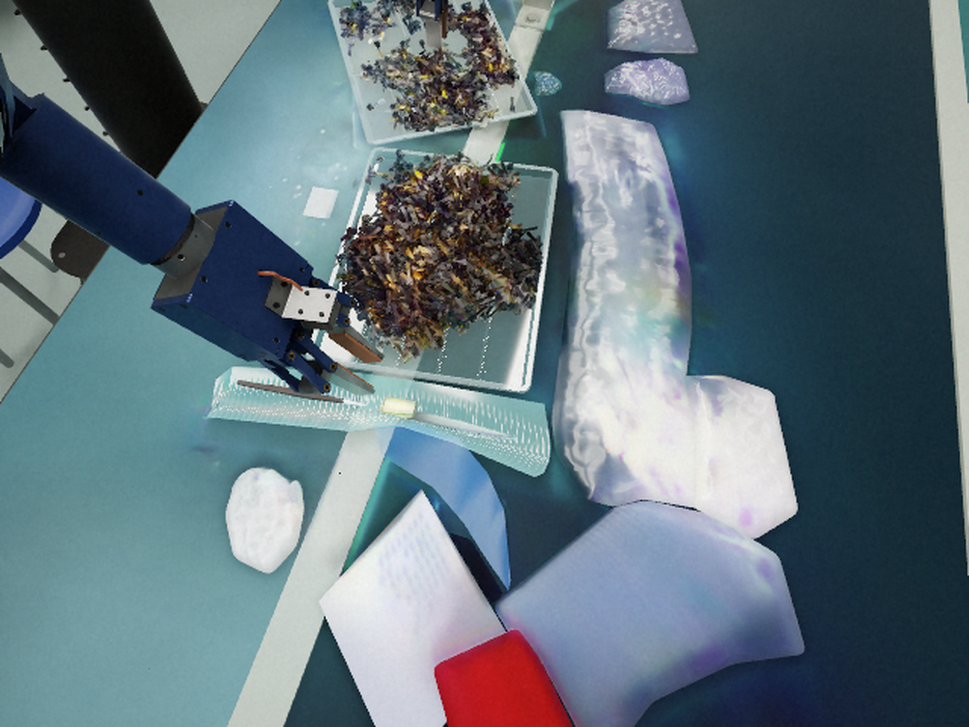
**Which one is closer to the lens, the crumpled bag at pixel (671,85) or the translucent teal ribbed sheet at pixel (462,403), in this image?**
the translucent teal ribbed sheet

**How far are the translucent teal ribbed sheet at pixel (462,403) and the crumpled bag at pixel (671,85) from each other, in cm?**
57.2cm

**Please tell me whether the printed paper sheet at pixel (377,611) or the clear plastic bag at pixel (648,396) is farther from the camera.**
the clear plastic bag

